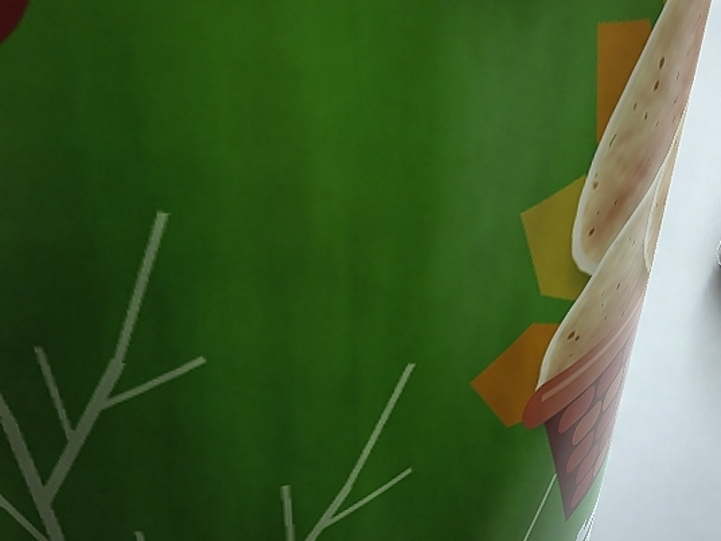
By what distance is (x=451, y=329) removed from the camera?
3.9 centimetres

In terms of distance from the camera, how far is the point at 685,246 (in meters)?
0.263

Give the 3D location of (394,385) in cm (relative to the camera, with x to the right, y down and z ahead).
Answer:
(0.2, 0.5, 3.9)

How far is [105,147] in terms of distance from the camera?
3.0 centimetres

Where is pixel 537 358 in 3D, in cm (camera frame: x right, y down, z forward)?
(0.9, 0.4, 4.4)

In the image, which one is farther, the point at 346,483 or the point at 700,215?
the point at 700,215

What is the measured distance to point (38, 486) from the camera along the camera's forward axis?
0.039m

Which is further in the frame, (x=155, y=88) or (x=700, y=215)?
(x=700, y=215)

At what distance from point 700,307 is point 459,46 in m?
0.239

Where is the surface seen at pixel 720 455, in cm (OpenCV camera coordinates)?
(9.4, 4.8, 22.7)

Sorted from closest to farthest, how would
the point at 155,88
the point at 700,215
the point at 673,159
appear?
the point at 155,88
the point at 673,159
the point at 700,215

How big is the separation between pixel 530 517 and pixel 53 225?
0.034m

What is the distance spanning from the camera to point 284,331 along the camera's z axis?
0.117 ft

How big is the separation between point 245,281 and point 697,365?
0.231 meters

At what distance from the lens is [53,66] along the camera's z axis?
2.9 centimetres

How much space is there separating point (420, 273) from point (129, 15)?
0.052ft

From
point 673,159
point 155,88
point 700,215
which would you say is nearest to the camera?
point 155,88

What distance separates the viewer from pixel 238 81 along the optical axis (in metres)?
0.030

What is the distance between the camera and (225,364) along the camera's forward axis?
0.118 feet

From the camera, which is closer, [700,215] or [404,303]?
[404,303]

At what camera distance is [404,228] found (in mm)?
35
